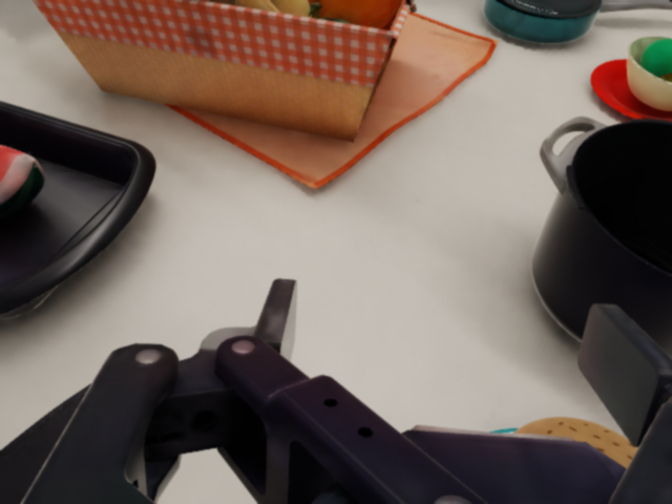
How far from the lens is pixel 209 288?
318 millimetres

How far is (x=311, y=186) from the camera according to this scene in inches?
14.56

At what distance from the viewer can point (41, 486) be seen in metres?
0.075

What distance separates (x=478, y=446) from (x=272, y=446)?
0.036m

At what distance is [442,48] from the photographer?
0.516 meters

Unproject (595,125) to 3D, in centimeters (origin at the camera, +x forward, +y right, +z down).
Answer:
(30.2, 14.6, -7.1)

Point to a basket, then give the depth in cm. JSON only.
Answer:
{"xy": [251, 71], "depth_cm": 37.9}

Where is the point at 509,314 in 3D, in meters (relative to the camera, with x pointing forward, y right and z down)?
(0.313, 0.101, 0.036)

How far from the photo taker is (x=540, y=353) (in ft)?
0.973

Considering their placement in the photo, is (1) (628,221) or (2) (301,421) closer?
(2) (301,421)

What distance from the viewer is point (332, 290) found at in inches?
12.62

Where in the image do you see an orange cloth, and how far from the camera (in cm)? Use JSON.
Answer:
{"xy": [406, 92], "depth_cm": 46.3}

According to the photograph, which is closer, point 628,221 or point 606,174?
point 606,174

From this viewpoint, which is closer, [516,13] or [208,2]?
[208,2]

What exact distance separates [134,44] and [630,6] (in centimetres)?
48.6

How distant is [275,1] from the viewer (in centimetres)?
37.5

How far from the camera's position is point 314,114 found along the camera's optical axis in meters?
0.399

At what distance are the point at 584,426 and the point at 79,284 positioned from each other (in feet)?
0.900

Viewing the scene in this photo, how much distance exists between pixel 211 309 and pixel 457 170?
207 mm
